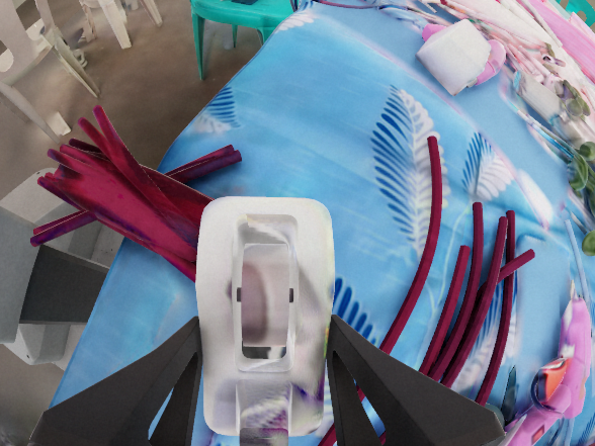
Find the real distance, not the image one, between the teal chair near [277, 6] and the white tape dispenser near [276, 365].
approx. 39.0 in
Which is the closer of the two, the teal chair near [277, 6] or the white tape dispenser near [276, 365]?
the white tape dispenser
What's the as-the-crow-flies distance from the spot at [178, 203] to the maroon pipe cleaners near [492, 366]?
approx. 8.0 in
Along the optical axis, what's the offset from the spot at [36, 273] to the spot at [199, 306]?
approx. -6.8 in
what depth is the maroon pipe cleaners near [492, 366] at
approx. 5.1 in
